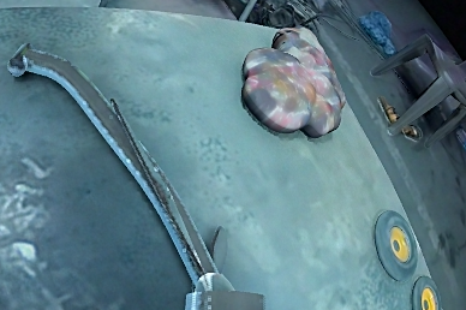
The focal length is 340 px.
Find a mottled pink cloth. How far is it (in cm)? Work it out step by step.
Pixel: (296, 65)
Edge pixels: (267, 48), (319, 136)
Span in the image = sqrt((319 - 267)^2 + (136 - 48)^2) = 102 px
Physical span: about 11.7 cm
Distance from the camera = focal length * physical span / span in the image = 340 * 11.7 / 102 = 39.0 cm
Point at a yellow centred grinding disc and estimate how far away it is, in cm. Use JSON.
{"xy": [392, 263], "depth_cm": 36.0}
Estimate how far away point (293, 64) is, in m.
0.37
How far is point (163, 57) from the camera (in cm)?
33.4
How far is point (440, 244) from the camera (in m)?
1.43
